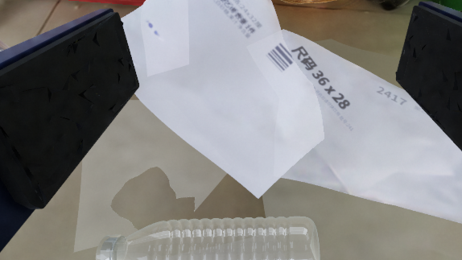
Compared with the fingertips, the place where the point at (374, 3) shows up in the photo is higher.
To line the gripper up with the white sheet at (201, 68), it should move 7.7 centimetres to the left and 11.2 centimetres down.
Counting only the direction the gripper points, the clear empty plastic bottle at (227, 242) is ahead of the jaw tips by 7.5 centimetres.
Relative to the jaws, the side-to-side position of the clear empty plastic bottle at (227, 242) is 3.7 centimetres to the left.
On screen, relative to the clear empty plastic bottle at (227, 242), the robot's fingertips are higher.
